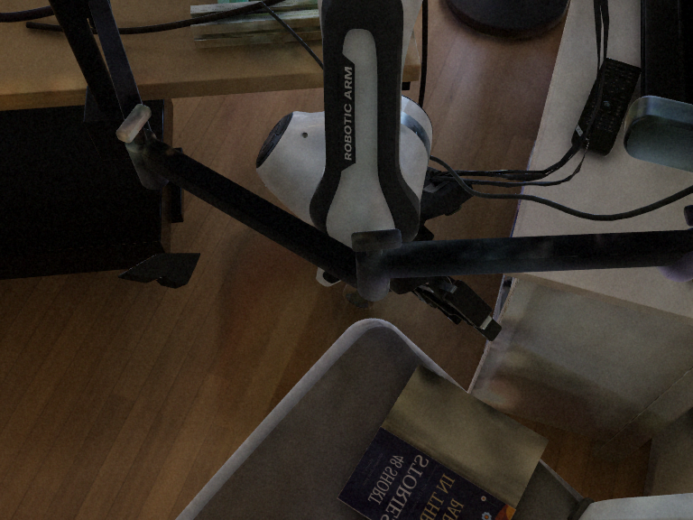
straight-line distance the dark purple paperback at (423, 452) to point (309, 493) (millimeters) ... 151
camera-nearest of point (309, 493) and point (106, 498) ... point (309, 493)
shallower of point (642, 229) and point (14, 227) ... point (642, 229)
depth separation point (540, 443) to point (591, 493) (millimeters) ... 468
distance point (106, 498) to point (642, 229) (millimeters) ... 1071
estimated depth of the dark purple paperback at (423, 452) (millimeters) ... 894
true distance point (347, 445) to point (14, 227) (millimeters) ... 844
camera range to point (347, 445) (millimeters) ... 931
